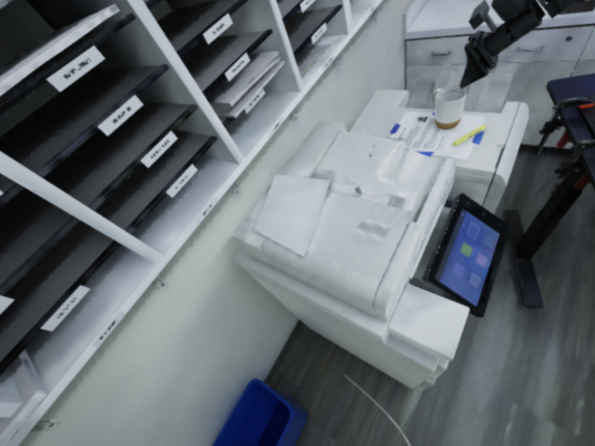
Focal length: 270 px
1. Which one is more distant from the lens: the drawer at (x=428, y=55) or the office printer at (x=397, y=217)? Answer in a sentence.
In this photo, of the drawer at (x=428, y=55) and the office printer at (x=397, y=217), the more distant one is the drawer.
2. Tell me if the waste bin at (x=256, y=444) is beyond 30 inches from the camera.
Yes.
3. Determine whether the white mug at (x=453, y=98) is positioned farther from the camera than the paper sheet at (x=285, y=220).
Yes.
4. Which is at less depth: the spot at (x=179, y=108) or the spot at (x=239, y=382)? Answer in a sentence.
Comparing the spot at (x=179, y=108) with the spot at (x=239, y=382), the nearer to the camera is the spot at (x=179, y=108).
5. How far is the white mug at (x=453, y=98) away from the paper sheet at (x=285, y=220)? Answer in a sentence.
The white mug at (x=453, y=98) and the paper sheet at (x=285, y=220) sit about 29 inches from each other.
